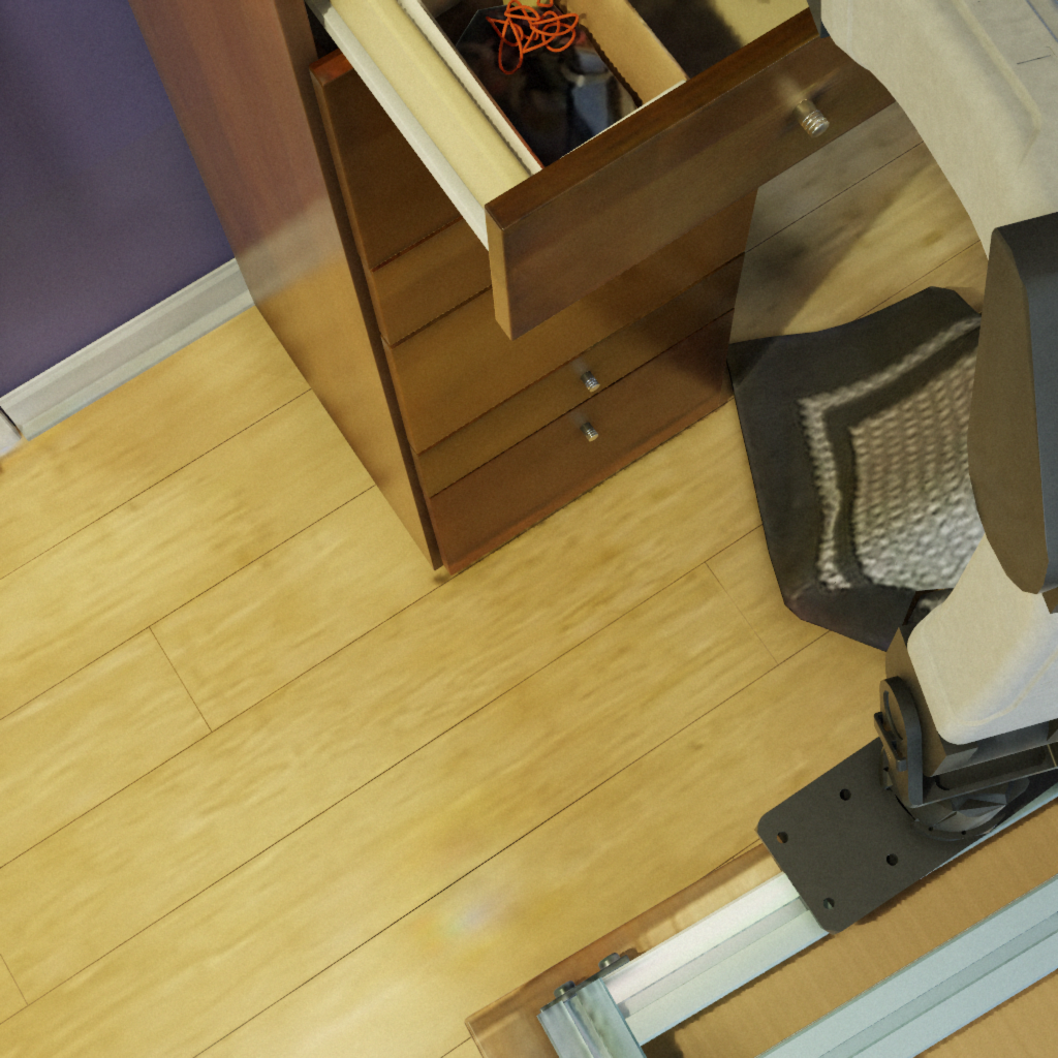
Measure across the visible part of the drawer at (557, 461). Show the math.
True size ≈ 35.2 cm
Endpoints: (435, 533), (725, 364)
Apparent size = sqrt((725 - 435)^2 + (533 - 364)^2) = 336 px
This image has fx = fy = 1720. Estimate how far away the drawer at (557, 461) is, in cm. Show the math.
Depth = focal length * true size / apparent size = 1720 * 35.2 / 336 = 180.2 cm
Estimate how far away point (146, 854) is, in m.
1.778
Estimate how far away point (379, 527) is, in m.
1.877
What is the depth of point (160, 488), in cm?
189.9
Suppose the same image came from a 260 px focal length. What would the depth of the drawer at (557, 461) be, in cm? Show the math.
Depth = focal length * true size / apparent size = 260 * 35.2 / 336 = 27.2 cm
